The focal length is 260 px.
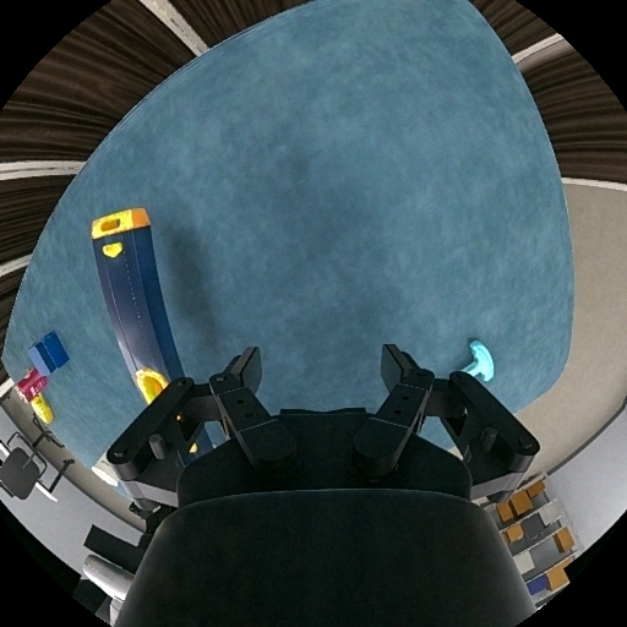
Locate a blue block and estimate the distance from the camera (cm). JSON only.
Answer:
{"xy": [53, 349], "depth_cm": 28.5}

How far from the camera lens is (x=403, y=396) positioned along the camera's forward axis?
0.269ft

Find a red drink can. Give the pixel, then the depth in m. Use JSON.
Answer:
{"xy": [31, 381], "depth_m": 0.306}

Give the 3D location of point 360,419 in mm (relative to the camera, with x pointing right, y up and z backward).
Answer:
(16, -36, -80)

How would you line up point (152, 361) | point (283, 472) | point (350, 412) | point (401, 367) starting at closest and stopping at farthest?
point (283, 472) < point (350, 412) < point (401, 367) < point (152, 361)

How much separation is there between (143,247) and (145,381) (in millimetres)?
122

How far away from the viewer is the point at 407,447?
0.212ft

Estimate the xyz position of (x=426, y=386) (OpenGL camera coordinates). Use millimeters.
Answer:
(46, -30, -95)

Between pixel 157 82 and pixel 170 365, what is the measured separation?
2.754ft

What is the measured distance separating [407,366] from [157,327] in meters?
0.178

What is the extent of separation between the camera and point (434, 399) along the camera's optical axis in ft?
0.330

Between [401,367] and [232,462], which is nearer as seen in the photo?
[232,462]

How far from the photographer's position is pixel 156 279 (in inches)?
6.82

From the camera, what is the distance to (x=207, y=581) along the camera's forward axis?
15mm

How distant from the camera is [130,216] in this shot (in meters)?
0.137

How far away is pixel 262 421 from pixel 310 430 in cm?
1.6

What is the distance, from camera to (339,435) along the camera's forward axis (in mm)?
73

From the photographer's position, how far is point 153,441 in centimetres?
6.4

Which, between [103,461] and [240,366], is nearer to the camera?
[240,366]
